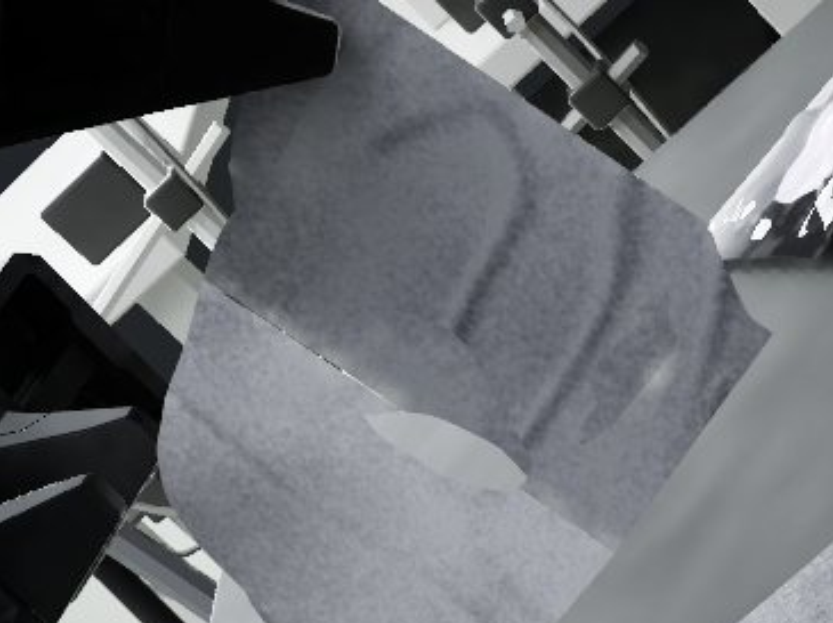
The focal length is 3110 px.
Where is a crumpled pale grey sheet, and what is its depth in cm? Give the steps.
Position in the image: (393, 605)
Endpoints: (214, 246), (622, 541)
Span in the image = √((622 - 214)² + (541 - 246)²) = 503 px
Real span ≈ 10.4 cm
Distance = focal length × real span / span in the image = 3110 × 10.4 / 503 = 64.3 cm
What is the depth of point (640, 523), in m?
1.04
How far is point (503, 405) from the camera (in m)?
0.64
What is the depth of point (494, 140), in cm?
62.7
